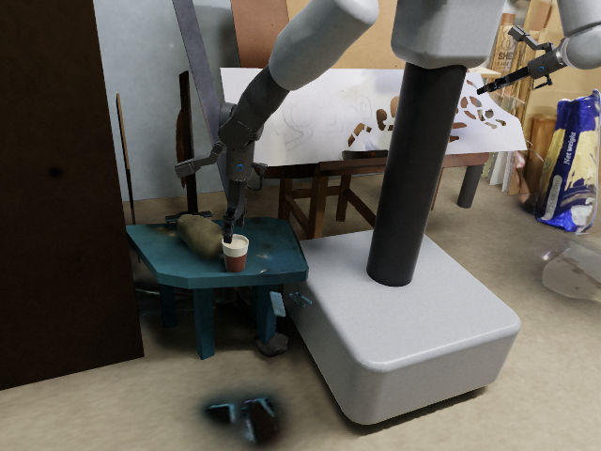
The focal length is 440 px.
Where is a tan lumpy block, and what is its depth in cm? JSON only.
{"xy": [204, 240], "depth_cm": 103.7}
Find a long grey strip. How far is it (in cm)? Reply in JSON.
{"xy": [181, 7], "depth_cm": 108.2}
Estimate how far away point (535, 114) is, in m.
2.225
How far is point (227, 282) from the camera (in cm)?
104.0
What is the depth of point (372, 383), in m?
0.959
